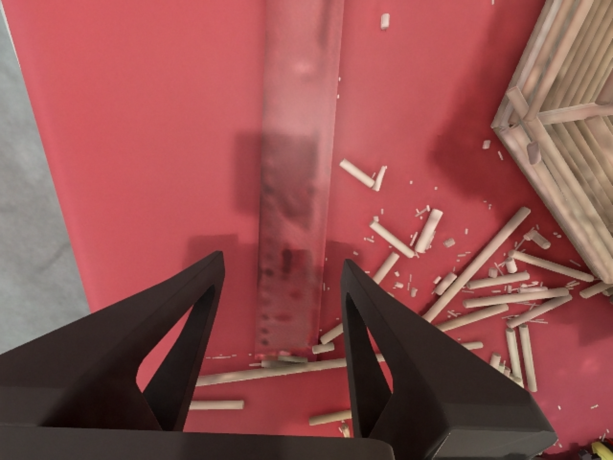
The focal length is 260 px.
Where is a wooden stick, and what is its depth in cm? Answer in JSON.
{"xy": [343, 414], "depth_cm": 18.6}
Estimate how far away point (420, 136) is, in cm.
14.2
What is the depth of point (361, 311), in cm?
8.6
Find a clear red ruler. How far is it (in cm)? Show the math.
Pixel: (295, 74)
Opposite edges: (260, 178), (330, 181)
Apparent size = sqrt((330 - 260)^2 + (181 - 178)^2) = 70 px
True size ≈ 3.8 cm
Distance = focal length * true size / apparent size = 260 * 3.8 / 70 = 14.1 cm
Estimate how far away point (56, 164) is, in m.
0.141
